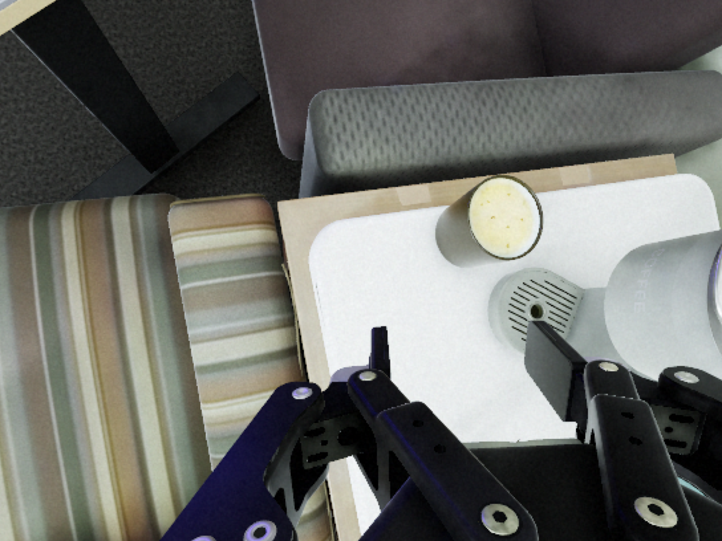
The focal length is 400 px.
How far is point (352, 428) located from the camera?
11.0 cm

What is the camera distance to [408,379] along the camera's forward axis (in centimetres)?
46.8

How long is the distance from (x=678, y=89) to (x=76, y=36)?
3.027 feet

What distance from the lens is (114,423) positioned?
632 mm

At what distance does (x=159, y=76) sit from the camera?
1117 millimetres

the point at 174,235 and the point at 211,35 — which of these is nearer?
the point at 174,235

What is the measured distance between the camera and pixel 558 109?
0.619 metres

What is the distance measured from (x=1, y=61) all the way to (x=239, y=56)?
54.7 cm

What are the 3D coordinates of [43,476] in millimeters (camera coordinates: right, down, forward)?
(-464, 306, 609)

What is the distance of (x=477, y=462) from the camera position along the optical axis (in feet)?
0.241

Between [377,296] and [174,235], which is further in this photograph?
[174,235]

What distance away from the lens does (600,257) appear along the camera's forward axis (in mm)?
535

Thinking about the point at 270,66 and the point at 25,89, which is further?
the point at 25,89

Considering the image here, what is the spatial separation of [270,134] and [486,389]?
3.062ft

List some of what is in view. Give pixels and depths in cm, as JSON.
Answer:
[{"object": "drip tray grate", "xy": [538, 312], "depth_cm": 48.9}, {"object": "coffee maker drip tray", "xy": [491, 313], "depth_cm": 48.1}, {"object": "dark brown tapered cup", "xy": [473, 227], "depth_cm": 40.3}]

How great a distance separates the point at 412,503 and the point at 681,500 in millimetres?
45

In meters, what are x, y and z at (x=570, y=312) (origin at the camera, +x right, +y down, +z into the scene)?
(0.262, 0.054, 0.486)

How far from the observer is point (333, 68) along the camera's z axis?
0.755 metres
